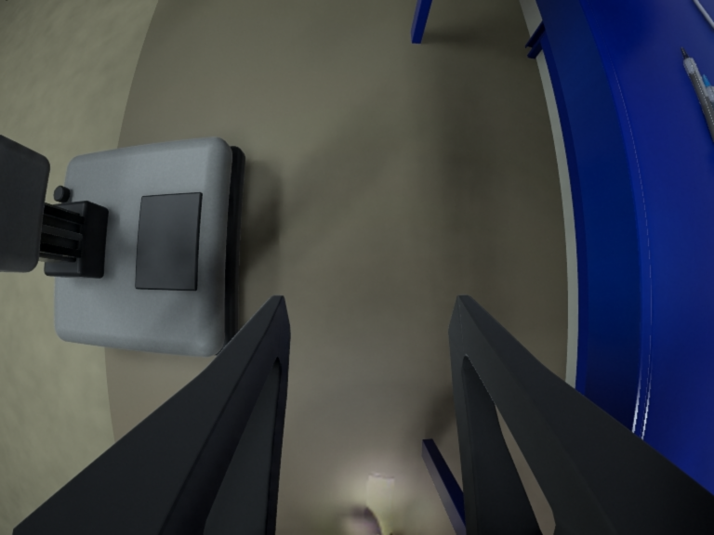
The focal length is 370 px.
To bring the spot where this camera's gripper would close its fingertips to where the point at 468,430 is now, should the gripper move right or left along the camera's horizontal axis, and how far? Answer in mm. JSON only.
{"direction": "right", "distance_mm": 22}

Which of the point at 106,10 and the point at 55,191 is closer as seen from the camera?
the point at 55,191

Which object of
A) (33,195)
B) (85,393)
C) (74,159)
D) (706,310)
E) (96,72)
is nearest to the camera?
(706,310)

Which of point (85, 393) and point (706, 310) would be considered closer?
point (706, 310)

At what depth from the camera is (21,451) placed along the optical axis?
0.811 m

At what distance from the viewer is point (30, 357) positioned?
84.1cm

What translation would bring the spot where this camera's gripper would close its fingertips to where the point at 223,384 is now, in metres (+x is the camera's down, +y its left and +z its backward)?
(0.007, 0.024, 0.039)

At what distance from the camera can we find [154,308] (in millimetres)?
667

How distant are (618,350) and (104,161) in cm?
96.1

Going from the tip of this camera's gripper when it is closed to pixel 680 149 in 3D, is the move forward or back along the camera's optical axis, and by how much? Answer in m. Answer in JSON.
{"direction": "forward", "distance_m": 0.090}

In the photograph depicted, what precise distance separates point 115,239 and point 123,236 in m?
0.022

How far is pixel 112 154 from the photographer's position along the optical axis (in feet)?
2.273

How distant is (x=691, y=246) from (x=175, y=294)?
30.53 inches

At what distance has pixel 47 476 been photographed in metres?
0.808

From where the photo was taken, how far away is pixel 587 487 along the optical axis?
0.031 metres

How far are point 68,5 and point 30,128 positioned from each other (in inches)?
25.54

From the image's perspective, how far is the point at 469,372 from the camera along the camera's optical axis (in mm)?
81

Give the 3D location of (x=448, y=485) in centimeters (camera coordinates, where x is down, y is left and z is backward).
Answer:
(41.7, -17.5, -59.8)

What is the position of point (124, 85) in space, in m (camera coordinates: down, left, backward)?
(-0.587, 0.752, -0.911)

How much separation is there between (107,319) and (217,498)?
0.790 meters

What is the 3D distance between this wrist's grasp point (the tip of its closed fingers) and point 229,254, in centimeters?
73.3

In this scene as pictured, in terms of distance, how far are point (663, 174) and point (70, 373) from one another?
1327mm

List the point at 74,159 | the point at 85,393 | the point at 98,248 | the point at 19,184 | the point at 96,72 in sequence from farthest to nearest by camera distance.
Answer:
the point at 96,72
the point at 85,393
the point at 74,159
the point at 98,248
the point at 19,184

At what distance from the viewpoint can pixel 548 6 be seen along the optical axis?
0.771 ft

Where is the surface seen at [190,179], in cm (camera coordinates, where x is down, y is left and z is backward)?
(-18.2, 34.5, -68.8)

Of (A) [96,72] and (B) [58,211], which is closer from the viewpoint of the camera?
(B) [58,211]

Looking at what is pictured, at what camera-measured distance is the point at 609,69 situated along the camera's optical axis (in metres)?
0.185
